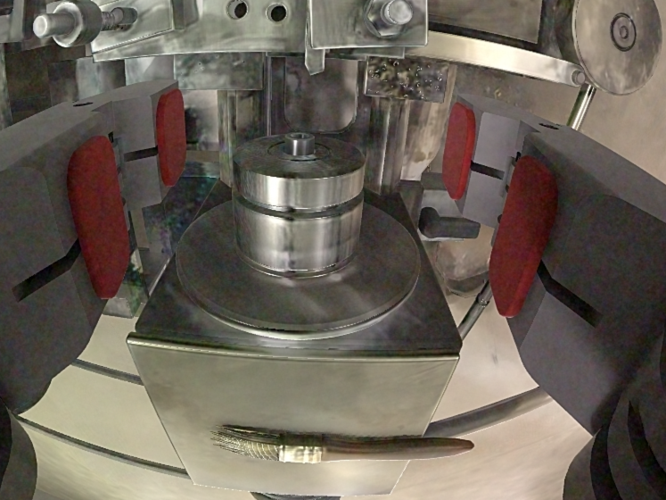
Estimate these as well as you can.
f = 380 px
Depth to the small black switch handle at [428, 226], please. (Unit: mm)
489 mm
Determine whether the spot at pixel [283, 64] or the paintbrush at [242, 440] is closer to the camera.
The paintbrush at [242, 440]
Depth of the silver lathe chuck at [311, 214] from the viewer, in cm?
17.4 cm
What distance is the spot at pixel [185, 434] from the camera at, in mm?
199 mm
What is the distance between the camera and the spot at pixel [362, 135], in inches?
11.8 in
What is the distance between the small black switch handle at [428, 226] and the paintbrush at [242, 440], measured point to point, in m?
0.376 m
